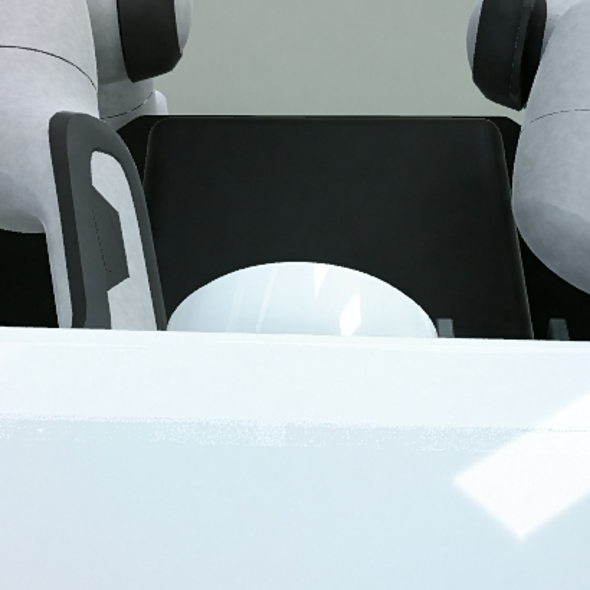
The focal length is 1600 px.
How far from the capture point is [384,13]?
1.94m

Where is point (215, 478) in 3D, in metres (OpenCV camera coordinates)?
(-0.011, 0.024, 0.212)

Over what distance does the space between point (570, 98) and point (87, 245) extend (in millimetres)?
319

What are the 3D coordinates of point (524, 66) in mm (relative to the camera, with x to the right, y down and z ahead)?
(158, -157, 1106)

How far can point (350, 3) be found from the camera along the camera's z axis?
6.419 ft

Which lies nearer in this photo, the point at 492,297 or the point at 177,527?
the point at 177,527

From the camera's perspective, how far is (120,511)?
20.7 centimetres

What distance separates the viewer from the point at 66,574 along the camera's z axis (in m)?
0.20

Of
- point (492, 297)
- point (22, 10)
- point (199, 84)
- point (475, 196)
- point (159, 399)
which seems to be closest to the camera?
point (159, 399)

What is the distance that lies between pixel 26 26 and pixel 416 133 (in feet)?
1.48

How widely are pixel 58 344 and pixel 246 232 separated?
1008mm

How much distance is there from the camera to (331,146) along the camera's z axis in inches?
52.18

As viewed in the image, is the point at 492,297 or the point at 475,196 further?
the point at 475,196

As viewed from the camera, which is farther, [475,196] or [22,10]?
[475,196]

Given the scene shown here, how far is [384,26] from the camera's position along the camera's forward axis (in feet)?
6.29

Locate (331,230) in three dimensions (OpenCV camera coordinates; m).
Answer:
(0.028, -0.049, 1.240)

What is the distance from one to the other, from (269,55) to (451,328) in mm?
819

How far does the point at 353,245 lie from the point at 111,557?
1030mm

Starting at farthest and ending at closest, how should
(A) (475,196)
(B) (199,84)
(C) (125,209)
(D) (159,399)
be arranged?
1. (B) (199,84)
2. (A) (475,196)
3. (C) (125,209)
4. (D) (159,399)

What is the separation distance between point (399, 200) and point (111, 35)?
0.29m

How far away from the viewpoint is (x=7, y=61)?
3.147 feet

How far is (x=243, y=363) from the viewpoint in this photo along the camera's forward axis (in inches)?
9.00

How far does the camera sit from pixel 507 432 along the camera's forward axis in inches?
8.58
